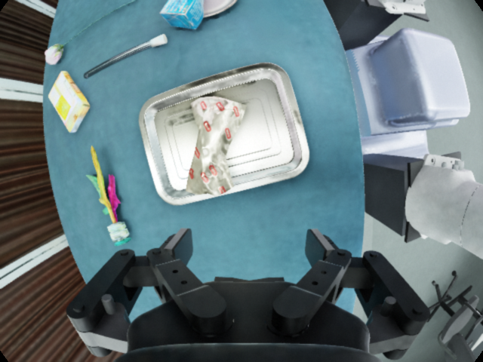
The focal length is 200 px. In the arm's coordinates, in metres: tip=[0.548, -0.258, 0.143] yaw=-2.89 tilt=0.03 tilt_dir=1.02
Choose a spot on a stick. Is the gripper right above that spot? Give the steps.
Stick: pixel (126, 55)
Spot straight below the gripper: (251, 189)
Offset right in the image ~ -0.226 m
Offset up in the image ~ 0.246 m
Image right, in the arm's axes = (cos(yaw), sin(yaw)) = (cos(-2.89), sin(-2.89)) = (-0.969, -0.249)
Image up, in the arm's axes = (-sin(yaw), cos(yaw)) = (0.249, -0.969)
Move = offset right * image right + offset up * image up = -0.226 * (-0.969, -0.249) + 0.246 * (0.249, -0.969) = (0.280, -0.182) m
Goal = tip + move = (0.548, -0.258) + (0.280, -0.182) = (0.828, -0.440) m
Distance to move = sqrt(0.280**2 + (-0.182)**2) = 0.334 m
Lined up (within 0.02 m)? 0.334 >= 0.02, so no
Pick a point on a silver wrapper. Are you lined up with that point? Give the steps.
Silver wrapper: pixel (217, 179)
Spot straight below the gripper: (251, 189)
Offset right in the image ~ -0.048 m
Offset up in the image ~ 0.021 m
Image right, in the arm's axes = (cos(yaw), sin(yaw)) = (cos(-2.89), sin(-2.89)) = (-0.969, -0.249)
Image up, in the arm's axes = (-sin(yaw), cos(yaw)) = (0.249, -0.969)
Move = offset right * image right + offset up * image up = -0.048 * (-0.969, -0.249) + 0.021 * (0.249, -0.969) = (0.052, -0.008) m
Goal = tip + move = (0.548, -0.258) + (0.052, -0.008) = (0.600, -0.266) m
Distance to move = sqrt(0.052**2 + (-0.008)**2) = 0.053 m
Lined up (within 0.02 m)? 0.053 >= 0.02, so no
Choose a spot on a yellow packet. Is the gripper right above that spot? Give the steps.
Yellow packet: pixel (69, 104)
Spot straight below the gripper: (251, 189)
Offset right in the image ~ -0.372 m
Offset up in the image ~ 0.174 m
Image right, in the arm's axes = (cos(yaw), sin(yaw)) = (cos(-2.89), sin(-2.89)) = (-0.969, -0.249)
Image up, in the arm's axes = (-sin(yaw), cos(yaw)) = (0.249, -0.969)
Move = offset right * image right + offset up * image up = -0.372 * (-0.969, -0.249) + 0.174 * (0.249, -0.969) = (0.404, -0.076) m
Goal = tip + move = (0.548, -0.258) + (0.404, -0.076) = (0.952, -0.334) m
Distance to move = sqrt(0.404**2 + (-0.076)**2) = 0.411 m
Lined up (within 0.02 m)? 0.411 >= 0.02, so no
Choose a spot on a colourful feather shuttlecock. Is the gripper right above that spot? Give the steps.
Colourful feather shuttlecock: pixel (115, 228)
Spot straight below the gripper: (251, 189)
Offset right in the image ~ -0.243 m
Offset up in the image ~ -0.070 m
Image right, in the arm's axes = (cos(yaw), sin(yaw)) = (cos(-2.89), sin(-2.89)) = (-0.969, -0.249)
Image up, in the arm's axes = (-sin(yaw), cos(yaw)) = (0.249, -0.969)
Move = offset right * image right + offset up * image up = -0.243 * (-0.969, -0.249) + (-0.070) * (0.249, -0.969) = (0.218, 0.128) m
Goal = tip + move = (0.548, -0.258) + (0.218, 0.128) = (0.766, -0.130) m
Distance to move = sqrt(0.218**2 + 0.128**2) = 0.253 m
Lined up (within 0.02 m)? 0.253 >= 0.02, so no
